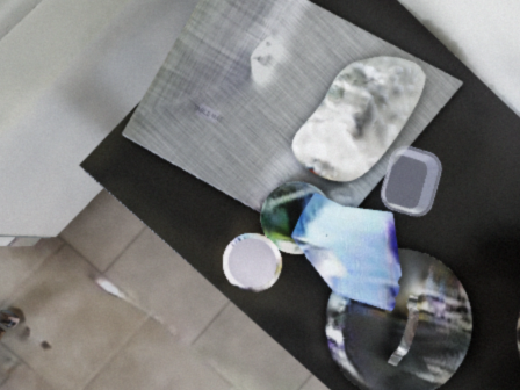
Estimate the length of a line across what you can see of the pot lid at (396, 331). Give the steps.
True span ~ 21.7 cm
Opposite edges: (340, 368), (464, 288)
Span in the image = sqrt((464 - 340)**2 + (368 - 288)**2) = 148 px
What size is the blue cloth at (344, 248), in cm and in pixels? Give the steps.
True span ~ 16.4 cm
Opposite edges: (291, 234), (400, 264)
Span in the image = sqrt((400 - 291)**2 + (264 - 234)**2) = 113 px
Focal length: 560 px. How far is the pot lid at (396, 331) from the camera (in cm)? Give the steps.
Distance = focal length * true span / span in the image = 560 * 21.7 / 148 = 82.1 cm
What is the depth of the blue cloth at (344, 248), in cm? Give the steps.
Distance = focal length * true span / span in the image = 560 * 16.4 / 113 = 81.3 cm
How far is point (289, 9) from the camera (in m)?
0.833
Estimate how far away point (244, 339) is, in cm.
154.6
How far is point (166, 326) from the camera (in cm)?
152.8
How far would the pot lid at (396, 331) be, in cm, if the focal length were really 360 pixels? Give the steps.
Distance = focal length * true span / span in the image = 360 * 21.7 / 148 = 52.8 cm
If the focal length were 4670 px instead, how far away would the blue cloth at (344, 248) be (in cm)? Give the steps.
Distance = focal length * true span / span in the image = 4670 * 16.4 / 113 = 677.8 cm
